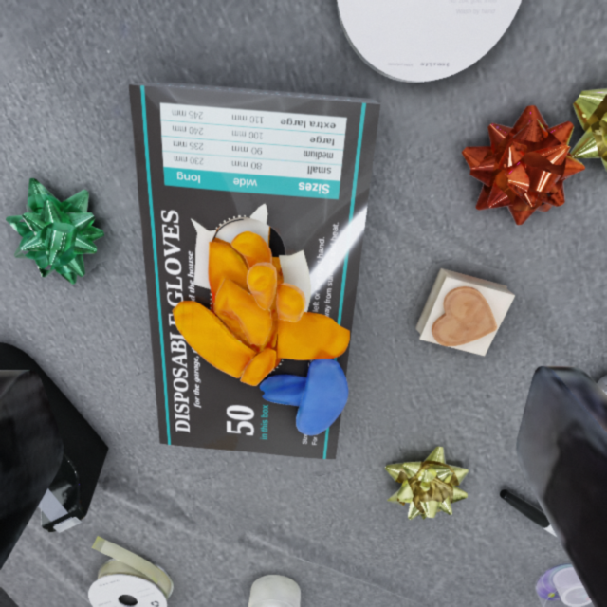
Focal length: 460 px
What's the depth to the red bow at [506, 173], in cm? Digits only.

27.1

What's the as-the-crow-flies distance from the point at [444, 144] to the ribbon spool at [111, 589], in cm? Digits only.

51.9

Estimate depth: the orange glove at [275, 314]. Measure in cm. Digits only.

27.2

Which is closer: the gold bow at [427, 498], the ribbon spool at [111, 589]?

gold bow

